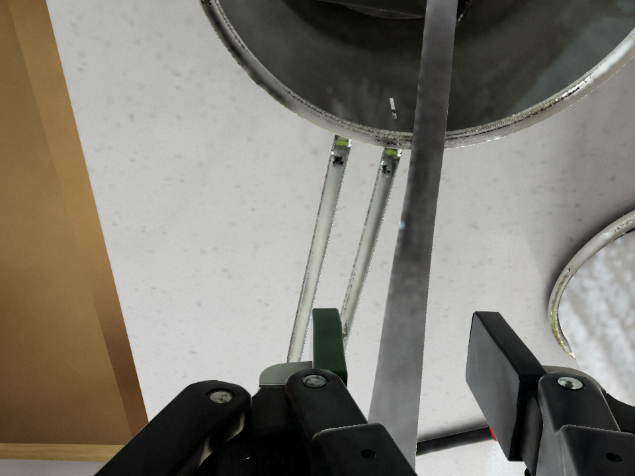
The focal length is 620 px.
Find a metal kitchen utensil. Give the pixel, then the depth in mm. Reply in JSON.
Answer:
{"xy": [411, 240], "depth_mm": 246}

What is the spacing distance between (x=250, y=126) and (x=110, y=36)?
0.087 metres

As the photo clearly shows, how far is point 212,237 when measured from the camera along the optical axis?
1.309 feet

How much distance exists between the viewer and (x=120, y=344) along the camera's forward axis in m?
1.783

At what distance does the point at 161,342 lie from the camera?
459mm

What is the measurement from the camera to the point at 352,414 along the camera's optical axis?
111 mm

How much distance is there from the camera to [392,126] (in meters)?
0.243

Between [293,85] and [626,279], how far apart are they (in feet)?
0.799

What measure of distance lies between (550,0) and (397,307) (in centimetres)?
15.4

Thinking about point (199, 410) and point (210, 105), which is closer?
point (199, 410)

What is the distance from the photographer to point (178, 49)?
0.324 metres

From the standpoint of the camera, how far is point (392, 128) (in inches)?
9.53

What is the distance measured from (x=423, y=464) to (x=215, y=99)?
38.1cm

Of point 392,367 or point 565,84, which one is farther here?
point 392,367

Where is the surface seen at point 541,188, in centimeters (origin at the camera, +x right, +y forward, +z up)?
(13.5, 37.6, 3.0)

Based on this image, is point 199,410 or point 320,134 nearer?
point 199,410

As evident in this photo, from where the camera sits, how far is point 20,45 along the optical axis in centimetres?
124.8

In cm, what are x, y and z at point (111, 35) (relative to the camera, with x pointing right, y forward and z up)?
(-10.7, 31.9, 10.6)
